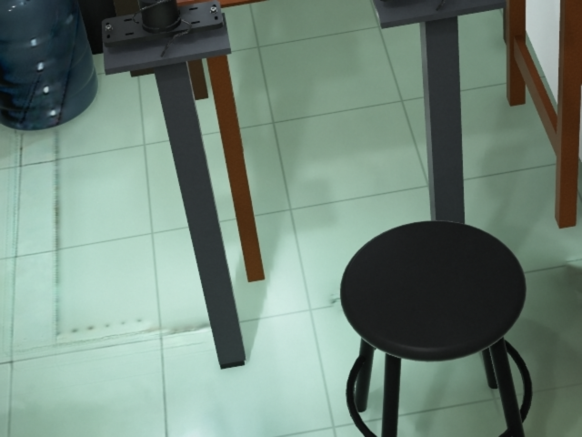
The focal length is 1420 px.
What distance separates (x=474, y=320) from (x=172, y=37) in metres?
0.67

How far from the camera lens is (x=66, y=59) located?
3.42m

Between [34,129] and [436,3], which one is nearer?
[436,3]

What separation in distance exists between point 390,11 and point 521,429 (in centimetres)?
75.9

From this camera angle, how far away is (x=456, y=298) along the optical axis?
2.33 metres

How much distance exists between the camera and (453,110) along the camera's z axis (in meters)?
2.50

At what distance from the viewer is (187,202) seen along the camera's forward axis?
8.426 feet

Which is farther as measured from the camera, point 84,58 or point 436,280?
point 84,58

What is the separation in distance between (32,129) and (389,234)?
1352 mm

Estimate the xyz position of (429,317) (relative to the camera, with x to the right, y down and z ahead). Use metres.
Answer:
(0.226, 0.161, 2.306)

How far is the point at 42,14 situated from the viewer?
3306 mm

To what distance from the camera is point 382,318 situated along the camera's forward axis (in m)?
2.32

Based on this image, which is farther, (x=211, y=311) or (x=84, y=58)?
(x=84, y=58)

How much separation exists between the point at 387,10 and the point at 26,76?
131.1cm

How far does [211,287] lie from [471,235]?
55.5 centimetres

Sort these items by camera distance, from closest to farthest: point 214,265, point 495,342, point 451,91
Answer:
point 495,342, point 451,91, point 214,265

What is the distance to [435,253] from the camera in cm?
241.0

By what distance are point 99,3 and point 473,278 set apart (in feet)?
5.34

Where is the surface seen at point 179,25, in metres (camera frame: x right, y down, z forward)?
(-0.183, -0.318, 2.331)

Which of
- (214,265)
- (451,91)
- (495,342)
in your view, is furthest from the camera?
(214,265)

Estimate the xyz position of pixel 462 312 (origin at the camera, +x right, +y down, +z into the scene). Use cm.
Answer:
(27.9, 15.3, 230.5)

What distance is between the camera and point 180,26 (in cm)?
232.8

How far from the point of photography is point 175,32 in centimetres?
232.2
